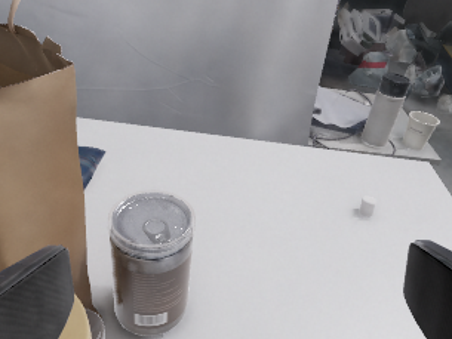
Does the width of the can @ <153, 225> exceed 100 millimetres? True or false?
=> false
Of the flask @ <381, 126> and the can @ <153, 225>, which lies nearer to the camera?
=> the can
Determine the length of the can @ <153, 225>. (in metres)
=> 0.135 metres
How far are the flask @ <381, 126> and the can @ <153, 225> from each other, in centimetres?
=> 82.0 centimetres
